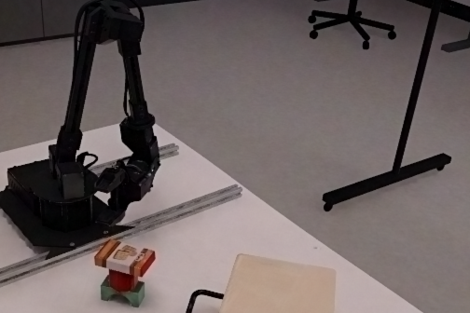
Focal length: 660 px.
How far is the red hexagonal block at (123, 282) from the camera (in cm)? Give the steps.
Real size ≈ 3.9 cm
Edges: (109, 279), (135, 285)
Size in the image = √((135 - 109)² + (285 - 279)²) = 27 px
Depth = focal length · real size / size in the image = 660 · 3.9 / 27 = 95.3 cm
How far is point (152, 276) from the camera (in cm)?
107.9
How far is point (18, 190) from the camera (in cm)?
117.9
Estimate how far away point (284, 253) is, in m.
1.17
